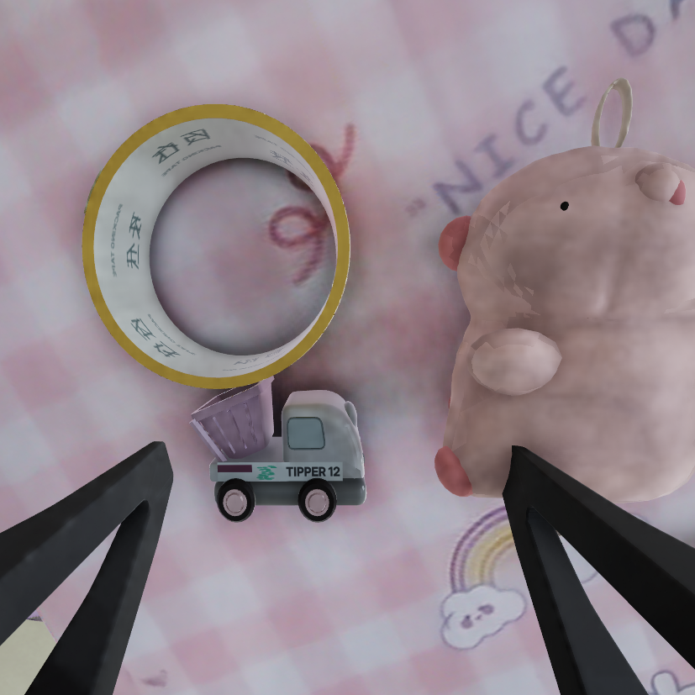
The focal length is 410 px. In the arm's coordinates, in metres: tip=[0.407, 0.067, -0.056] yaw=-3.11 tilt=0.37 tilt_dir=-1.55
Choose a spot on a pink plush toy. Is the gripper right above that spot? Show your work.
Pink plush toy: at (596, 325)
Where the gripper would land: (333, 421)
Error right in the picture ~ 0.061 m
Error up in the picture ~ 0.037 m
Picture right, in the arm's axes = (cos(yaw), sin(yaw)) = (cos(-3.11), sin(-3.11)) = (-1.000, -0.032)
Picture up, in the arm's axes = (-sin(yaw), cos(yaw)) = (0.032, -1.000)
Move = error right * picture right + error up * picture up = 0.061 * (-1.000, -0.032) + 0.037 * (0.032, -1.000) = (-0.060, -0.039) m
Goal = tip + move = (0.407, 0.067) + (-0.060, -0.039) = (0.347, 0.028) m
Distance to move = sqrt((-0.060)**2 + (-0.039)**2) = 0.072 m
Lined up (within 0.02 m)? 0.072 >= 0.02, so no
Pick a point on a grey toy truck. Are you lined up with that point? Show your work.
Grey toy truck: at (320, 423)
Where the gripper would land: (333, 421)
Error right in the picture ~ -0.005 m
Error up in the picture ~ -0.001 m
Picture right, in the arm's axes = (cos(yaw), sin(yaw)) = (cos(-3.11), sin(-3.11)) = (-1.000, -0.032)
Picture up, in the arm's axes = (-sin(yaw), cos(yaw)) = (0.032, -1.000)
Move = error right * picture right + error up * picture up = -0.005 * (-1.000, -0.032) + (-0.001) * (0.032, -1.000) = (0.005, 0.001) m
Goal = tip + move = (0.407, 0.067) + (0.005, 0.001) = (0.412, 0.068) m
Distance to move = sqrt(0.005**2 + 0.001**2) = 0.005 m
Lined up (within 0.02 m)? 0.005 < 0.02, so yes
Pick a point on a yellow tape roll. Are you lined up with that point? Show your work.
Yellow tape roll: at (150, 159)
Where the gripper would land: (333, 421)
Error right in the picture ~ -0.059 m
Error up in the picture ~ 0.087 m
Picture right, in the arm's axes = (cos(yaw), sin(yaw)) = (cos(-3.11), sin(-3.11)) = (-1.000, -0.032)
Picture up, in the arm's axes = (-sin(yaw), cos(yaw)) = (0.032, -1.000)
Move = error right * picture right + error up * picture up = -0.059 * (-1.000, -0.032) + 0.087 * (0.032, -1.000) = (0.062, -0.085) m
Goal = tip + move = (0.407, 0.067) + (0.062, -0.085) = (0.469, -0.018) m
Distance to move = sqrt(0.062**2 + (-0.085)**2) = 0.105 m
Lined up (within 0.02 m)? 0.105 >= 0.02, so no
